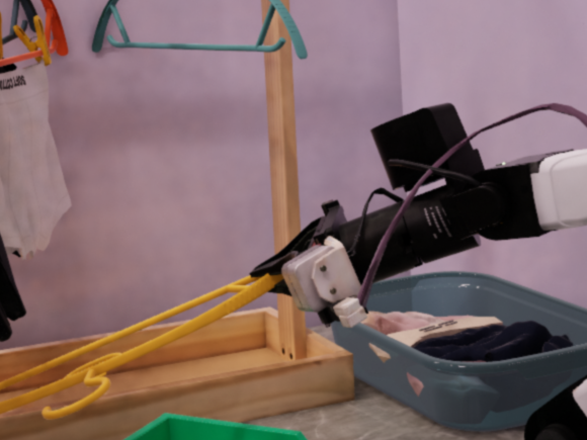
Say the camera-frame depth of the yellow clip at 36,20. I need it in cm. 150 cm
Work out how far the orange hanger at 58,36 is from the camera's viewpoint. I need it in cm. 159 cm
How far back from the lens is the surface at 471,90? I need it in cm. 170 cm
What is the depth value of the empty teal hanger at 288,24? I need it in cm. 135 cm
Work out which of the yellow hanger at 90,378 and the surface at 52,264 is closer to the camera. The yellow hanger at 90,378
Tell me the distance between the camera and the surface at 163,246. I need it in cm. 172 cm
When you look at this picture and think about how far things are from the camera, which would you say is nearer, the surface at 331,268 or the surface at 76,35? The surface at 331,268
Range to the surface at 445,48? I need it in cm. 173 cm
